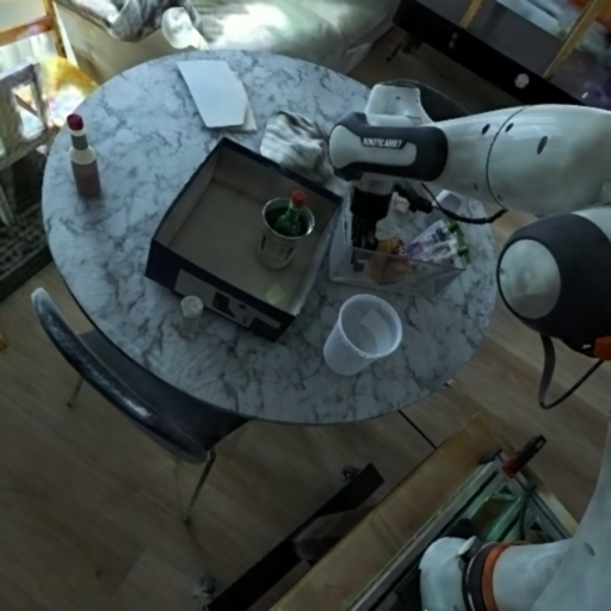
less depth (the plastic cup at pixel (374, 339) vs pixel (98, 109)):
the plastic cup at pixel (374, 339)
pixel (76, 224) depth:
84.6 cm
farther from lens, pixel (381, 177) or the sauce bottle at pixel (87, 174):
the sauce bottle at pixel (87, 174)
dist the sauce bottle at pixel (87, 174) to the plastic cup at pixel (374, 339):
61.3 cm
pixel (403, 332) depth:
93.9 cm
